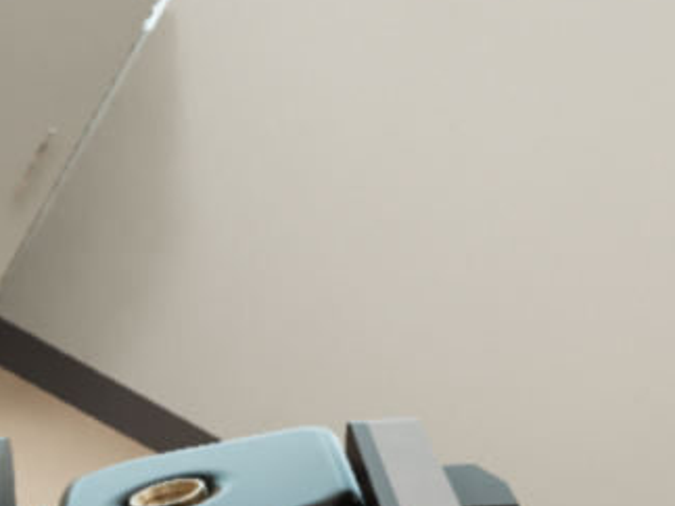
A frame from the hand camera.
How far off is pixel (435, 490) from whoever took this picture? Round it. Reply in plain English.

The distance from the camera to pixel (435, 490) comes out to 14 cm.

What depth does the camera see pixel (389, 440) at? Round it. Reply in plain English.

The camera sees pixel (389, 440) at a depth of 15 cm.

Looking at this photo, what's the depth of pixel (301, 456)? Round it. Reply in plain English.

The distance between the lens and pixel (301, 456) is 16 cm.

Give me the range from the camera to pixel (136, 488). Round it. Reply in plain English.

Pixel (136, 488) is at a depth of 16 cm.

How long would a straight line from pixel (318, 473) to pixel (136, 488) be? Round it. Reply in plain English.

The real-world distance between pixel (318, 473) and pixel (136, 488) is approximately 2 cm.

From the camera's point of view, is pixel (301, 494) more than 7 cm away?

yes

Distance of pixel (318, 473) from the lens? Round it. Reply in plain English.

The image puts pixel (318, 473) at a depth of 15 cm.

